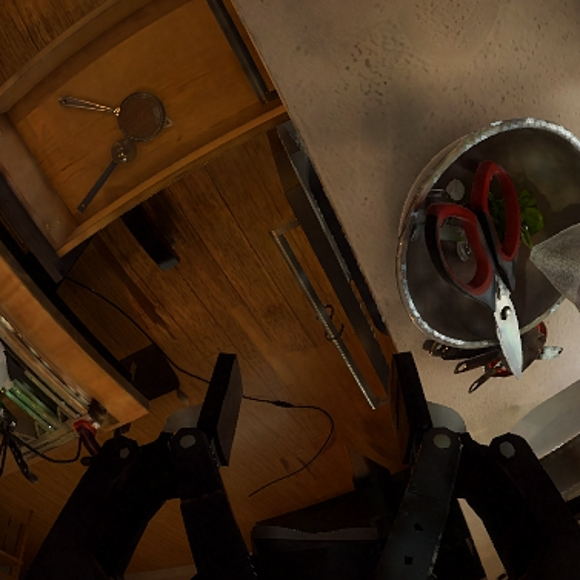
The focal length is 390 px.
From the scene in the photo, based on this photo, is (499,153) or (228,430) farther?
(499,153)

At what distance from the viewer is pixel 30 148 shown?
52.0 centimetres

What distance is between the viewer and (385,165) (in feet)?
0.981

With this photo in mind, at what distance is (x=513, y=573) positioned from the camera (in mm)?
76

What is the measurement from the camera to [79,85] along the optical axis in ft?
1.586

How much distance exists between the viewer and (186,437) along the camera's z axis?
0.342 feet

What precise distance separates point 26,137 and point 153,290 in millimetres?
894

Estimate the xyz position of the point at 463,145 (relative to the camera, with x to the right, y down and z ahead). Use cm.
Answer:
(10.8, -9.1, 21.7)

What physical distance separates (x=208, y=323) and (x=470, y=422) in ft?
3.683

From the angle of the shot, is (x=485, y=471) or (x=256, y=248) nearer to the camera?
(x=485, y=471)

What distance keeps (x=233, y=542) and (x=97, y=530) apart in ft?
0.125

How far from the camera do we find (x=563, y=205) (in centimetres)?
28.8

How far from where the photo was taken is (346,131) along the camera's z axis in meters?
0.282

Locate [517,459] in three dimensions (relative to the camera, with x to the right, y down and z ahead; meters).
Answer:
(0.062, 0.047, 0.088)

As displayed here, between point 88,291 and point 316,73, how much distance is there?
133.9 centimetres

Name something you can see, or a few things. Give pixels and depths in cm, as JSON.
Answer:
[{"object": "open wooden drawer", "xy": [126, 43], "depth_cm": 46.3}]

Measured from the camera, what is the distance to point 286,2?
0.226m
